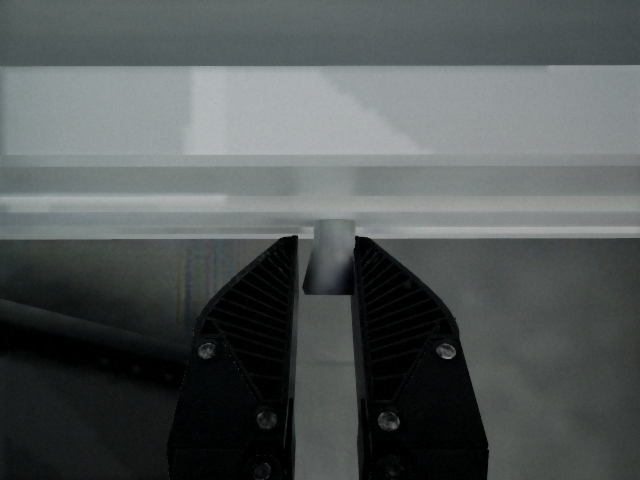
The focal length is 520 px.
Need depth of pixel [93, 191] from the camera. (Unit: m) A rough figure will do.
That's 0.10 m.
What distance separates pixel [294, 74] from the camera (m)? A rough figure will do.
It's about 0.08 m away.
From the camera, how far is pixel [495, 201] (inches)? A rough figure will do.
5 in or so.
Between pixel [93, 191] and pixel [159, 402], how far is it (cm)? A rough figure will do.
Roughly 50 cm.
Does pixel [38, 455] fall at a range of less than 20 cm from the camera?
Nope.
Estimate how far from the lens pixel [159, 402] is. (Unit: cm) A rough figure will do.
Its depth is about 55 cm.
